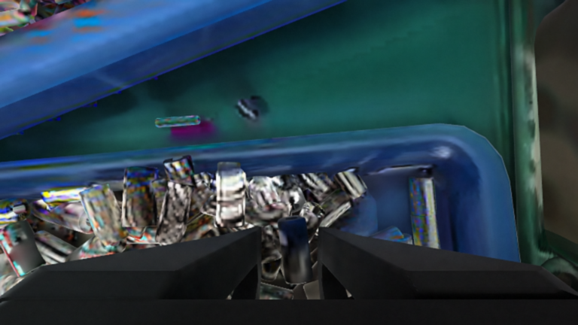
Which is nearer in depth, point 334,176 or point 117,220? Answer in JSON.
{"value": "point 117,220"}
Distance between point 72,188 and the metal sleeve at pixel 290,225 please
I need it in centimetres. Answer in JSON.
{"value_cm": 7.6}
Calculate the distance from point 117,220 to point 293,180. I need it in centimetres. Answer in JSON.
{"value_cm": 5.9}
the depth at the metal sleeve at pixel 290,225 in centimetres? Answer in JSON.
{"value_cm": 10.1}
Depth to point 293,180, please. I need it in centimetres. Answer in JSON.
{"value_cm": 11.9}
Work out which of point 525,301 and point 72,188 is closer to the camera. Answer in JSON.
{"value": "point 525,301"}
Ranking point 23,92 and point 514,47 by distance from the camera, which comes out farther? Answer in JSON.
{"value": "point 514,47"}
